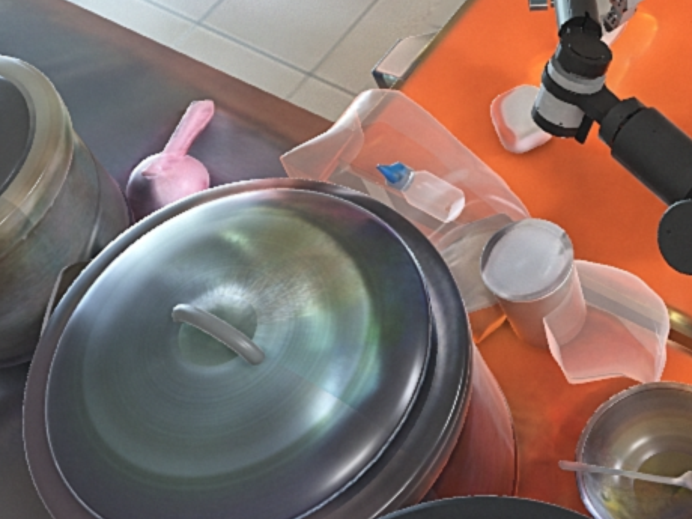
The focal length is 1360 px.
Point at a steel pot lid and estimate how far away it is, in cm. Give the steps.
Location: (244, 390)
Edges: (91, 514), (385, 221)
Span in pixels = sqrt((385 - 91)^2 + (514 - 221)^2) = 415 px
Physical span: about 41.5 cm
Depth = focal length * physical span / span in pixels = 1360 * 41.5 / 415 = 136.0 cm
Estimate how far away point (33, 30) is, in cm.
226.9
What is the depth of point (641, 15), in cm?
197.4
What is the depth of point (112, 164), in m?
2.046
